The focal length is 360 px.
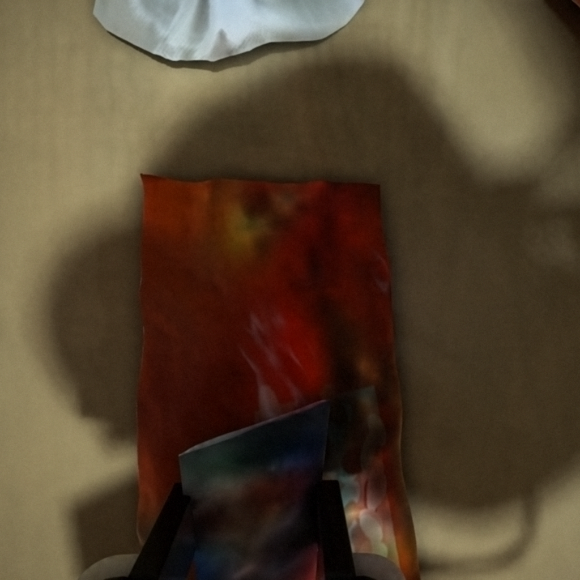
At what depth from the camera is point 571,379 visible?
0.527 ft

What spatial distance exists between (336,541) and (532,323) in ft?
0.419

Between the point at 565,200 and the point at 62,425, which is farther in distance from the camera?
the point at 62,425

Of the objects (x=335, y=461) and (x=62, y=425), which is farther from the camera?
(x=62, y=425)

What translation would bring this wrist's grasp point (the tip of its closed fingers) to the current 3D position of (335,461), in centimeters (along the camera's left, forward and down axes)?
(-2.9, 2.6, -0.3)

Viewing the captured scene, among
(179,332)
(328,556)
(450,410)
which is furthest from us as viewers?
(450,410)

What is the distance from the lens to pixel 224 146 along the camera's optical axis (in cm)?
16.7

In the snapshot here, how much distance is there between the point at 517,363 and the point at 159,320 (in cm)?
15.7

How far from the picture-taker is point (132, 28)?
159 mm

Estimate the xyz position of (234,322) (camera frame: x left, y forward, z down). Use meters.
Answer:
(0.022, 0.140, 0.012)

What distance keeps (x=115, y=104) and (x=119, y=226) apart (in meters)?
0.057

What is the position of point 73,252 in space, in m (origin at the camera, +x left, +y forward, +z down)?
(0.106, 0.177, -0.018)

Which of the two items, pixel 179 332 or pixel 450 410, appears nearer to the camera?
pixel 179 332

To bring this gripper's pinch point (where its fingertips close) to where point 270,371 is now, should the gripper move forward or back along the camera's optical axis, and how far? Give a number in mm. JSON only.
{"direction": "forward", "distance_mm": 22}

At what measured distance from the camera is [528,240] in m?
0.158

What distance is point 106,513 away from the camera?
0.187m

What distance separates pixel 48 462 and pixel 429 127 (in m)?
0.247

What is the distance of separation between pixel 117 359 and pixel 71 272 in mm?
49

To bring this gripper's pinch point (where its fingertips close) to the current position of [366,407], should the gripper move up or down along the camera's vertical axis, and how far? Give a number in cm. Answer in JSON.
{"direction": "up", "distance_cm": 2.4}

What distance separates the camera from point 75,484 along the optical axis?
0.187 meters

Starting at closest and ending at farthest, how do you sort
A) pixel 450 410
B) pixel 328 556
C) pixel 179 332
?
pixel 328 556, pixel 179 332, pixel 450 410

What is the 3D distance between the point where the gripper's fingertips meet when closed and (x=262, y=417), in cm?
3.1

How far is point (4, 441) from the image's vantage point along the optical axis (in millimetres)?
189

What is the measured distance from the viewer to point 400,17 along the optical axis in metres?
0.155

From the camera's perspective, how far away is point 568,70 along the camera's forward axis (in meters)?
0.151

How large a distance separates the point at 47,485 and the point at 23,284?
10.5 cm

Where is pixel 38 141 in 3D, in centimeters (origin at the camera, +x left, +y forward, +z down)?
(12.1, 17.4, -7.1)
